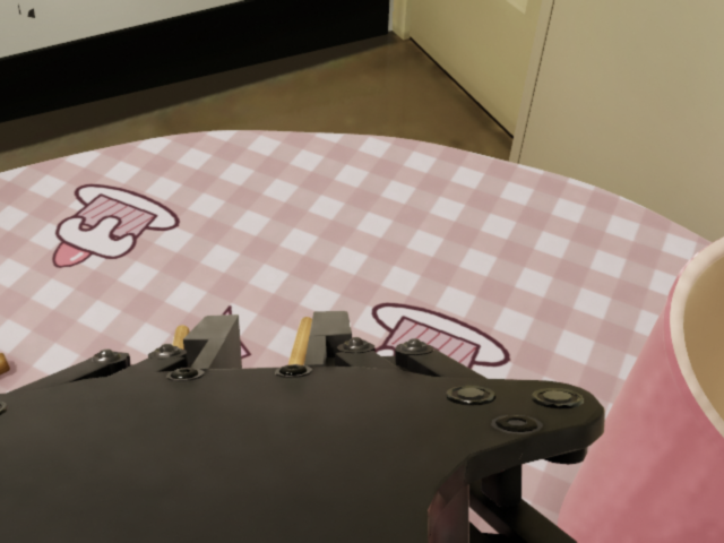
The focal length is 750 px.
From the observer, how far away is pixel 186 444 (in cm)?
7.9

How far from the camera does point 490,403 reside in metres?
0.09

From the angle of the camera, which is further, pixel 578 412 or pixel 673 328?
pixel 673 328

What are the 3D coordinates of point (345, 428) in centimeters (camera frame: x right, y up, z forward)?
(-0.2, -1.7, 8.3)

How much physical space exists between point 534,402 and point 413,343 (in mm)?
40

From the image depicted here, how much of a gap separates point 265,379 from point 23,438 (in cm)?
3.1

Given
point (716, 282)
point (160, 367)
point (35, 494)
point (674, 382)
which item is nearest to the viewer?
point (35, 494)

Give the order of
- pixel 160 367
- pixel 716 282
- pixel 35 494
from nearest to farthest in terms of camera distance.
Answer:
pixel 35 494 → pixel 160 367 → pixel 716 282

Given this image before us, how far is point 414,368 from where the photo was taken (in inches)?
4.86

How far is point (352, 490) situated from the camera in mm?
68

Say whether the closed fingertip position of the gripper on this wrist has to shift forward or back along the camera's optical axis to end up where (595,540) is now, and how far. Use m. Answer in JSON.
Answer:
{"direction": "forward", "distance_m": 0.041}

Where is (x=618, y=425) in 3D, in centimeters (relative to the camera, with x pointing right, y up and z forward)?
(6.4, -3.8, 18.7)

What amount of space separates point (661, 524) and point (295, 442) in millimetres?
122

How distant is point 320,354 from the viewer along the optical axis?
128 millimetres

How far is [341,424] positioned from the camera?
0.08m

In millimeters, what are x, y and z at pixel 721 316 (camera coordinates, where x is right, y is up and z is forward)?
(97, -12, 204)

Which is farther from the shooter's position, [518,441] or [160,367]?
[160,367]

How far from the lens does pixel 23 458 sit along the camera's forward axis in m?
0.08

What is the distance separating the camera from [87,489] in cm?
6.9

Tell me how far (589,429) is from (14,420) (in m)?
0.07

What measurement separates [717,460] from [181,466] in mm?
113

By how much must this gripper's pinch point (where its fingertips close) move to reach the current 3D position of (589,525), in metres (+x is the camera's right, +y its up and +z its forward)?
(0.080, -0.053, 0.044)

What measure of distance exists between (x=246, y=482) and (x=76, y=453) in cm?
2.1

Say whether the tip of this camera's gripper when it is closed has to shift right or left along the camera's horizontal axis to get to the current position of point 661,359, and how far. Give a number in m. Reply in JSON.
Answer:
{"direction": "right", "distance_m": 0.082}

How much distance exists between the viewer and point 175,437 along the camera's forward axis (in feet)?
0.27

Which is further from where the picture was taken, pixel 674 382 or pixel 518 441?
pixel 674 382

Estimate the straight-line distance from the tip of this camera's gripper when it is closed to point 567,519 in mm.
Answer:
119
